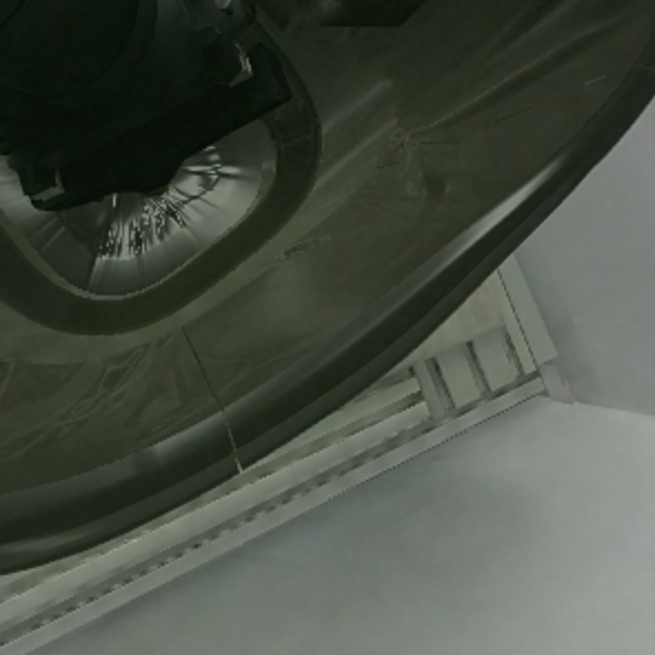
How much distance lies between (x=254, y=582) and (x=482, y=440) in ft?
0.626

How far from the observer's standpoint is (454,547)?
0.353 metres

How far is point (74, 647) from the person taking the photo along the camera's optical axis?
1.385 ft

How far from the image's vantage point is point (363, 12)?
17.9 centimetres

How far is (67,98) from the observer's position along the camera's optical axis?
7.36 inches

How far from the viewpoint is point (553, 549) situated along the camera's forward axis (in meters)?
0.314

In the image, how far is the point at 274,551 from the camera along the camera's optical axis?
1.448 feet

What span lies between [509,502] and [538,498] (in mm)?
17

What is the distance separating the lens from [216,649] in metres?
0.350

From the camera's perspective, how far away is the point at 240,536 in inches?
17.75

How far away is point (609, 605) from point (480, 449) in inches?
8.22

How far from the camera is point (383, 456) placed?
476 mm

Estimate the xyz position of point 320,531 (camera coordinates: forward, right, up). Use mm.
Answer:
(443, -5, -132)

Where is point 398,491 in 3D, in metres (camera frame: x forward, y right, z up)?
(0.456, 0.049, -0.110)

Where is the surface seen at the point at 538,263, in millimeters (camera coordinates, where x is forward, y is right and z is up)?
(447, 149, 47)

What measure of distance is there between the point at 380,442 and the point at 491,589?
0.179 metres

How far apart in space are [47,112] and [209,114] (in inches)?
2.04
